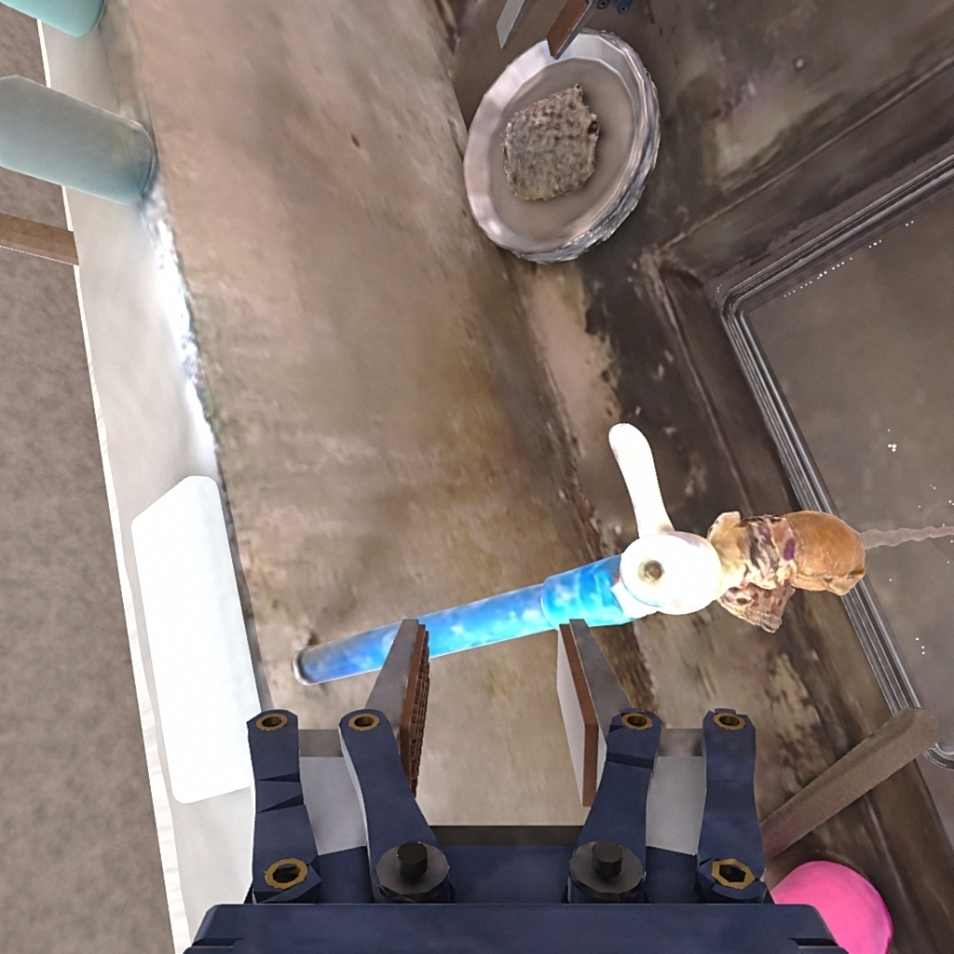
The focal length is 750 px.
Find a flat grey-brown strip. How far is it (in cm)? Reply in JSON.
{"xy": [906, 734], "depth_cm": 54.3}
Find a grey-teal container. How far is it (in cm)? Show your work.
Pixel: (47, 117)
Opposite edges: (56, 184), (83, 101)
Span in the image = √((83 - 56)² + (184 - 101)²) = 87 px
True span ≈ 5.3 cm
Distance = focal length × true span / span in the image = 750 × 5.3 / 87 = 45.7 cm
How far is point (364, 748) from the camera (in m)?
0.141
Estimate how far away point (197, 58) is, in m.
0.559
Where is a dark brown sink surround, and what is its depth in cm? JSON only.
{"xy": [885, 117], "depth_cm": 58.3}
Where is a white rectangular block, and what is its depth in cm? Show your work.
Pixel: (211, 627)
Opposite edges: (175, 486), (223, 792)
Span in the image = √((223 - 175)² + (792 - 486)²) = 310 px
True span ≈ 16.5 cm
Distance = focal length × true span / span in the image = 750 × 16.5 / 310 = 39.9 cm
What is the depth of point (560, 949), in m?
0.092
